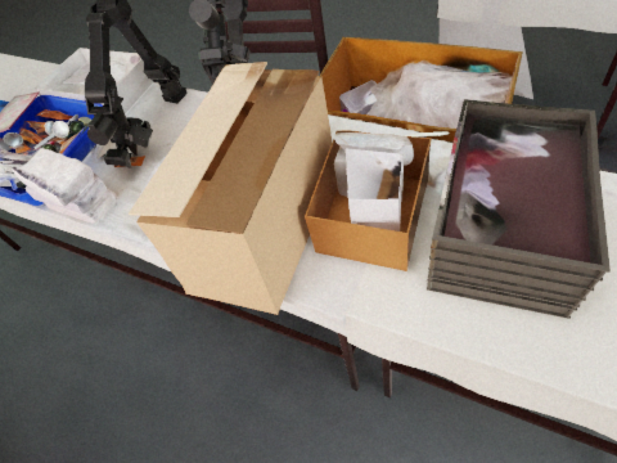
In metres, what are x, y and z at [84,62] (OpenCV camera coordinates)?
(-0.866, -0.653, 1.739)

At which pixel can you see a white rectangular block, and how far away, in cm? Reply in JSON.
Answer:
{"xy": [373, 169], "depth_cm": 96.2}

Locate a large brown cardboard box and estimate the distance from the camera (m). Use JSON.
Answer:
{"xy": [198, 197], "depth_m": 0.876}

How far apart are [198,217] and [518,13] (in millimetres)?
1599

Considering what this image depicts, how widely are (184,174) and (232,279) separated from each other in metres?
0.242

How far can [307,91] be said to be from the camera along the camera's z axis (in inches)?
39.04

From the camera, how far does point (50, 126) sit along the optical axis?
4.931 ft

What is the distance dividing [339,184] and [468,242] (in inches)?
16.74

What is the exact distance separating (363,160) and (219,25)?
1.786 feet

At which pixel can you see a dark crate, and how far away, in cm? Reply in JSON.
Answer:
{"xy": [541, 295], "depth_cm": 88.9}

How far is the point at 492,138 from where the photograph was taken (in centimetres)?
99.5

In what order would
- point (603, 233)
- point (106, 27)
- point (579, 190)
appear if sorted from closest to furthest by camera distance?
point (603, 233)
point (579, 190)
point (106, 27)

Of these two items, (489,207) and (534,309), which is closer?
(489,207)

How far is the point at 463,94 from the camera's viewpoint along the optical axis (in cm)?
151.9

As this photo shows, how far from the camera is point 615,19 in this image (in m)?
1.598

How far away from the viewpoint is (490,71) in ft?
5.022

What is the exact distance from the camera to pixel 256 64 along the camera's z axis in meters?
1.054

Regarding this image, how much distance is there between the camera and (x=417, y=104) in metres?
1.562

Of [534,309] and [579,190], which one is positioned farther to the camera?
[534,309]

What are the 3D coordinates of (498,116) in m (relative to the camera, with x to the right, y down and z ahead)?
(0.455, -0.276, 1.056)
